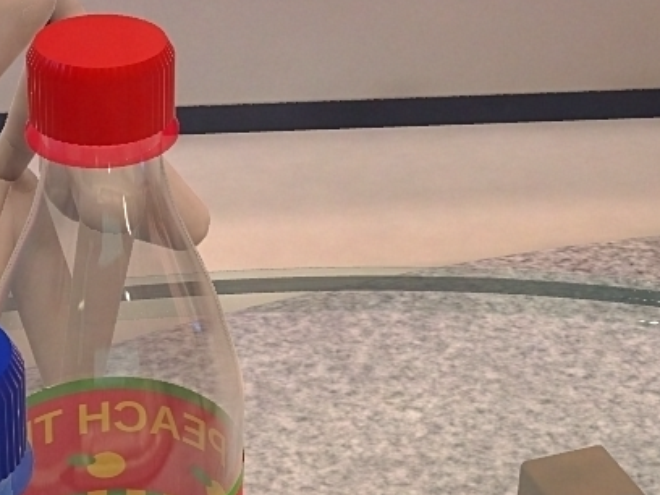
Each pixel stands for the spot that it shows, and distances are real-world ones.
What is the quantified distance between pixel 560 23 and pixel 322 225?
0.341 meters

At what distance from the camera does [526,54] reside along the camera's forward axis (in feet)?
5.694

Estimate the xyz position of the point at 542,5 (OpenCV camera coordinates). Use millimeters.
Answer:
(208, -237, 1707)

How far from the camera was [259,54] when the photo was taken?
5.547 feet

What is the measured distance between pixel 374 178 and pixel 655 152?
0.292m

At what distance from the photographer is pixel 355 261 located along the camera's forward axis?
1523mm

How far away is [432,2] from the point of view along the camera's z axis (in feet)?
5.536

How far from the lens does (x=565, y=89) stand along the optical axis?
5.793ft

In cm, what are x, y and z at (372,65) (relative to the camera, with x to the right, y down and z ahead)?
(4.2, -17.9, 171.6)

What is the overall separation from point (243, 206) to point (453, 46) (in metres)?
0.281

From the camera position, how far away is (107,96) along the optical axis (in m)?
0.341

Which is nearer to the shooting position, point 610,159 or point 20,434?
point 20,434

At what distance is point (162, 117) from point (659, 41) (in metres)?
1.457

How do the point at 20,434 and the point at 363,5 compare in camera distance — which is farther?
the point at 363,5

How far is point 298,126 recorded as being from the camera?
1744 millimetres

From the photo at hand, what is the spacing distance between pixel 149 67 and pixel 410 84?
4.597 feet

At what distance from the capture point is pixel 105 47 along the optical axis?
0.348 metres

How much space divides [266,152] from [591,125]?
34.0 centimetres

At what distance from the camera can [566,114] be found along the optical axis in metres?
1.784

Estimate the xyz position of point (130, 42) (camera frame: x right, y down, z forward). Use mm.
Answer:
(-40, -41, 351)
